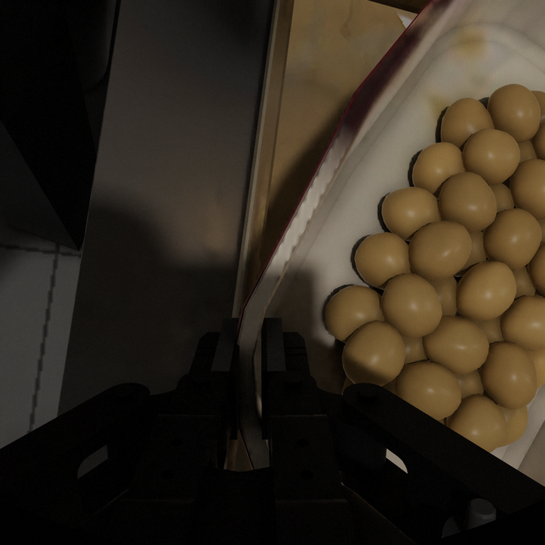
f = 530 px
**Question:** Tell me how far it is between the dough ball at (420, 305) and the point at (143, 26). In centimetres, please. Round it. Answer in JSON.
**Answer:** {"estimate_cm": 34}

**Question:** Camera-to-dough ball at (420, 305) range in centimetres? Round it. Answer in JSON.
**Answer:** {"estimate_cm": 20}

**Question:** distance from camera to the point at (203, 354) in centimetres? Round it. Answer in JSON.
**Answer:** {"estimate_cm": 16}

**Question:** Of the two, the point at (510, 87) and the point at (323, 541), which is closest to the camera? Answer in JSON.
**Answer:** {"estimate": "point at (323, 541)"}

